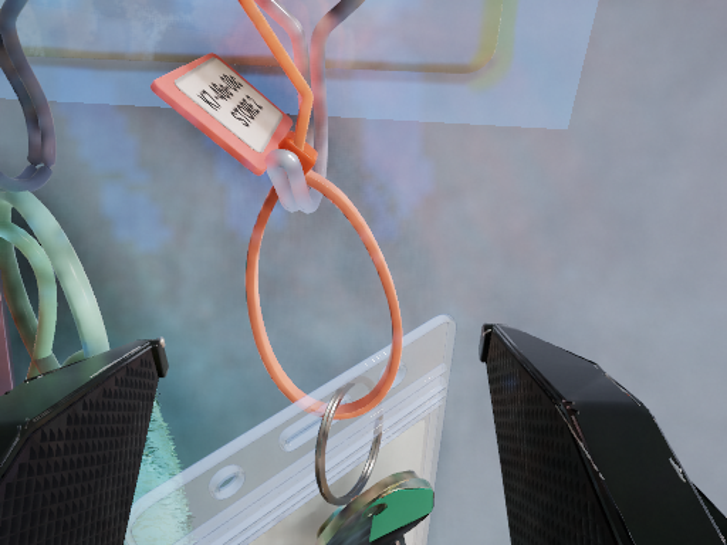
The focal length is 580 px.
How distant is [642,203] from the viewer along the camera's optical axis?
9.2 cm

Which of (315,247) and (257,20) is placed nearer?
(257,20)

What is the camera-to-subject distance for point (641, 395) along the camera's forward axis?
0.392 ft

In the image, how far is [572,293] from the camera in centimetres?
10.5

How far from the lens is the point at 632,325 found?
108 mm

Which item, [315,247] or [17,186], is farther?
[315,247]

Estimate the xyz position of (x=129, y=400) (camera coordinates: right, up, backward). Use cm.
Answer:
(-2.9, -1.6, -7.1)

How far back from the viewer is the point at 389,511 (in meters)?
0.108

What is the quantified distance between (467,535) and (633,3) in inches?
5.52

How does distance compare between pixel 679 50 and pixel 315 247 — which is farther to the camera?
pixel 315 247

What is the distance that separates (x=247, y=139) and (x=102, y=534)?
1.86 inches

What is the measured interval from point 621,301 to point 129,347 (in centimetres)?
8.3

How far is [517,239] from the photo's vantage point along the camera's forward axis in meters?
0.099

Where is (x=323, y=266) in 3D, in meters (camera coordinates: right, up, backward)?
(-0.008, 0.001, -0.108)

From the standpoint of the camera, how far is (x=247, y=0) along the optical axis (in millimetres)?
66

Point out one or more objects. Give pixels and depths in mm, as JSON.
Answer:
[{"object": "keychain", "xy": [359, 417], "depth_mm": 104}]

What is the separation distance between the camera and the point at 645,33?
3.02 inches

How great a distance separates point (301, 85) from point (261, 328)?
0.037 meters
